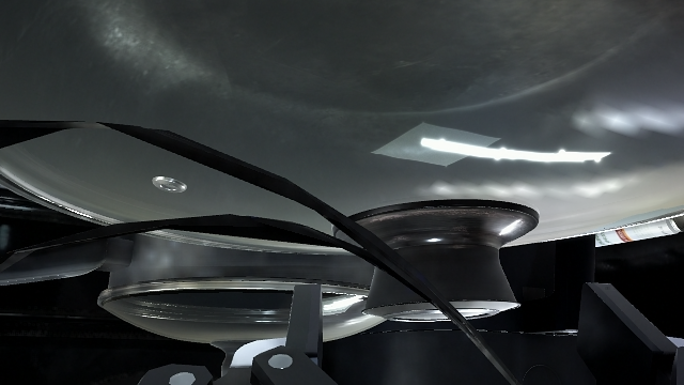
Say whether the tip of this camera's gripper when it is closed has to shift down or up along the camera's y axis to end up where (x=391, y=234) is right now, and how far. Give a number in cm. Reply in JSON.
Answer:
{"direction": "up", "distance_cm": 2.0}

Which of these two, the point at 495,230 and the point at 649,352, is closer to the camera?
the point at 649,352

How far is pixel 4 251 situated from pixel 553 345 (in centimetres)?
46.6

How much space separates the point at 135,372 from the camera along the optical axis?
0.473 m

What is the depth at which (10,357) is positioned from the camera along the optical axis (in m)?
0.435

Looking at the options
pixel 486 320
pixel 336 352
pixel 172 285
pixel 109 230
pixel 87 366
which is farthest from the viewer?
pixel 336 352

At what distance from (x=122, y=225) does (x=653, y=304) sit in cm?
69.9

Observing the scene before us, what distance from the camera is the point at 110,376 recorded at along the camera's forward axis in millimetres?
462

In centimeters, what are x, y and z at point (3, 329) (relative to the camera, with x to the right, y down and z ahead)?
(-27.2, 11.0, 46.8)

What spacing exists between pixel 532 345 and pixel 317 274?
0.925 ft

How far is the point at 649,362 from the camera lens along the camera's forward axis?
12.5 centimetres

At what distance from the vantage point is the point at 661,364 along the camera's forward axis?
4.87 inches

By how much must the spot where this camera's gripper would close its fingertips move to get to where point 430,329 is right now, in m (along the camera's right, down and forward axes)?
(0.044, 0.083, 0.319)

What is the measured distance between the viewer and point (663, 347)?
0.412 ft

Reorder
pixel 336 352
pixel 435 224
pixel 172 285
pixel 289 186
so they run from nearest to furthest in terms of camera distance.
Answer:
pixel 289 186
pixel 435 224
pixel 172 285
pixel 336 352

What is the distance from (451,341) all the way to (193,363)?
0.220 meters

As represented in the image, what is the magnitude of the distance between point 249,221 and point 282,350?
0.036 metres

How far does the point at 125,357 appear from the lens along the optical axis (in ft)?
1.560

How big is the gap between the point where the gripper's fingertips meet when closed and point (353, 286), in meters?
0.148

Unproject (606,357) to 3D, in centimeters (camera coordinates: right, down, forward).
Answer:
(6.5, 4.1, 14.3)

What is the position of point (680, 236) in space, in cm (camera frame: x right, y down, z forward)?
(37.1, 4.9, 63.9)

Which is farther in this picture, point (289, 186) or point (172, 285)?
point (172, 285)

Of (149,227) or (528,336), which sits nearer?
(149,227)

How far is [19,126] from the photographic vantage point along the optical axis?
8.5cm

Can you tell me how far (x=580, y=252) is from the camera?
0.480 metres

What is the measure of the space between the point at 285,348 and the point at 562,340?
0.470 meters

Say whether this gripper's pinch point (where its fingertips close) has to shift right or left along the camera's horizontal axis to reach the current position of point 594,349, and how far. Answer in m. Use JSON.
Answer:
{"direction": "right", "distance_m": 0.035}
